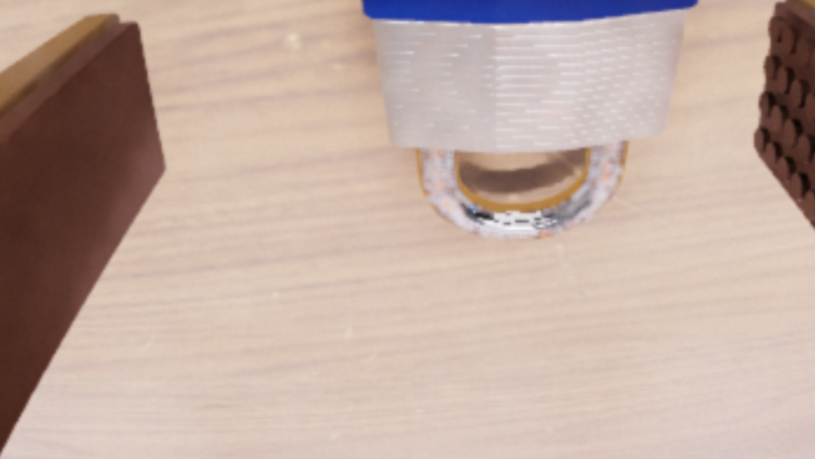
**Operator check: the point at x=83, y=317 left or right of TCP?**
left

**Self-check: in my camera frame, up or down to aim at the point at x=638, y=347?**
down

**From the wrist camera, does the point at x=638, y=347 show up left or right of the gripper?**
right

**In the direction the gripper is pointing, how far off is the point at x=638, y=347 (centimeters)? Round it.**
9

**If we only count the gripper's forward direction, how far is the point at x=83, y=317 from the fingertips (centimeters)? Round it.**
8

**how much left or right till im lined up with the metal lock at x=514, y=36
Measure in centimeters. Round it.**
right by 1

